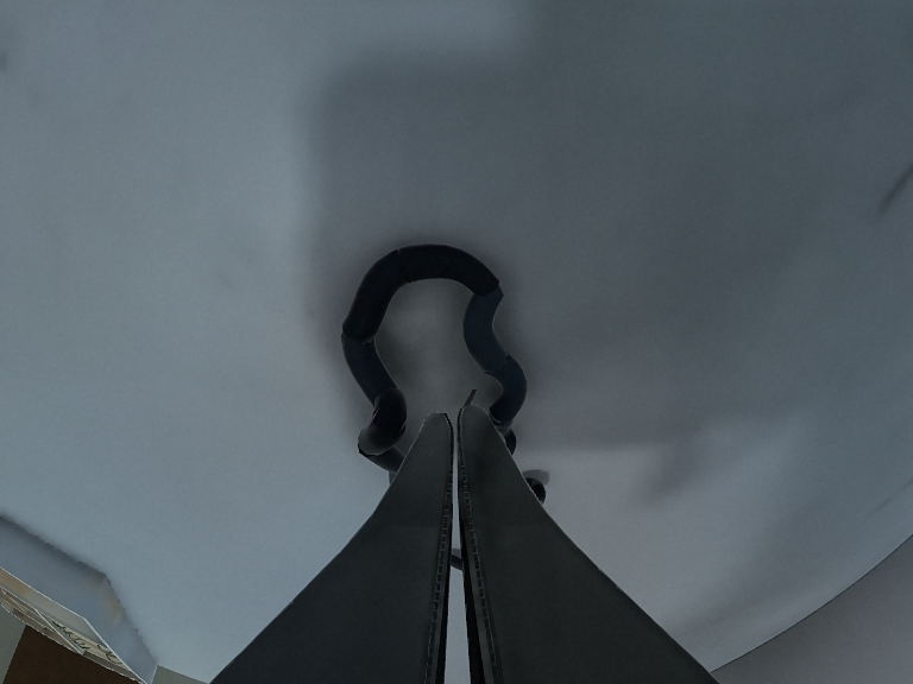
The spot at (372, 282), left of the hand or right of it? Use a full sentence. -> To center on the spot at (372, 282), the arm must translate left.
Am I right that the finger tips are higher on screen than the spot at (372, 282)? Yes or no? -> No.
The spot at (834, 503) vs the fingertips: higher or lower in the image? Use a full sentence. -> The spot at (834, 503) is lower in the image.
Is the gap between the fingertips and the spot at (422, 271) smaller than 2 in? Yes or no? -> yes
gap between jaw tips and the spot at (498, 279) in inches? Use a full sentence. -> Measured from the fingertips, the spot at (498, 279) is 1 in away.
